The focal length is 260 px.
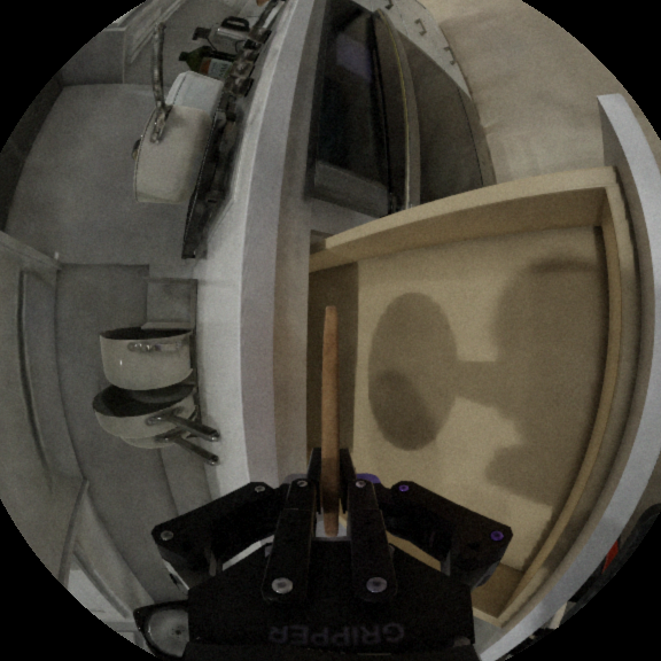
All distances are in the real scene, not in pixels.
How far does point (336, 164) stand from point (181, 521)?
381 mm

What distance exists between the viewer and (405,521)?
0.091 metres

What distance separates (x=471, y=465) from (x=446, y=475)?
0.119 feet

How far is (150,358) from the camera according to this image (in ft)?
1.530

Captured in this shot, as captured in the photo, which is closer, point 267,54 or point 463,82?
point 267,54

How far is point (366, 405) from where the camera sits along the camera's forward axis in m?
0.358

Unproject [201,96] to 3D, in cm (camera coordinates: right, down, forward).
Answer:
(-29.9, -53.1, 36.6)

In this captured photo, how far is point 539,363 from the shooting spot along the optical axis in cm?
17.1

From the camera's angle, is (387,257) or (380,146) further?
(380,146)

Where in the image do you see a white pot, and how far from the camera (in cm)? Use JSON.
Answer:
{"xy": [176, 172], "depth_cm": 31.7}

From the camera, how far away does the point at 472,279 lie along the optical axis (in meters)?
0.227

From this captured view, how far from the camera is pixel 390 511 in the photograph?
0.092 metres

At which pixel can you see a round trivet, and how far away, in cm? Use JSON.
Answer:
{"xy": [327, 500], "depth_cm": 11.0}

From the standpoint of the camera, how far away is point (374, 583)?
0.045 m

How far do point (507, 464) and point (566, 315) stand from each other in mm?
149

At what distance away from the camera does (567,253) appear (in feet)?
0.475

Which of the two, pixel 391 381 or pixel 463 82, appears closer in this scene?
pixel 391 381

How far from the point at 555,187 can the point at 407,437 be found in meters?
0.299

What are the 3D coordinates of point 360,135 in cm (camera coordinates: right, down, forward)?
(4.6, -30.2, 32.1)

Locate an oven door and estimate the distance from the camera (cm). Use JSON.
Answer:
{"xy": [424, 119], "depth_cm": 41.9}
